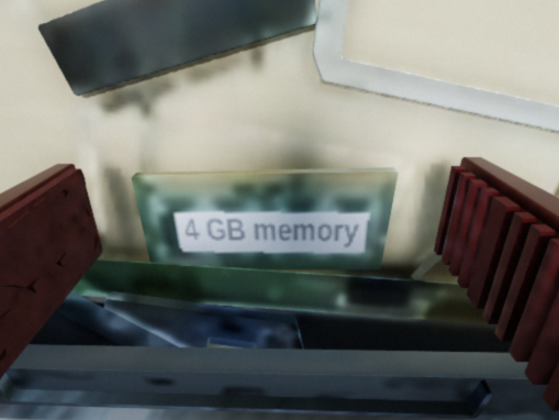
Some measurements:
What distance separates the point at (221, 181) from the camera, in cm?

It's 9.4 cm away.

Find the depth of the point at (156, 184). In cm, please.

Maybe 9.4 cm.

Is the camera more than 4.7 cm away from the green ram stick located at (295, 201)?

Yes.

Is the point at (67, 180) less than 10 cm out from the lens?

Yes.

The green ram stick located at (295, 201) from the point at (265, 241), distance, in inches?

It's about 0.6 in.

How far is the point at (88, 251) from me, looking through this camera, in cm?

Depth: 7.7 cm.

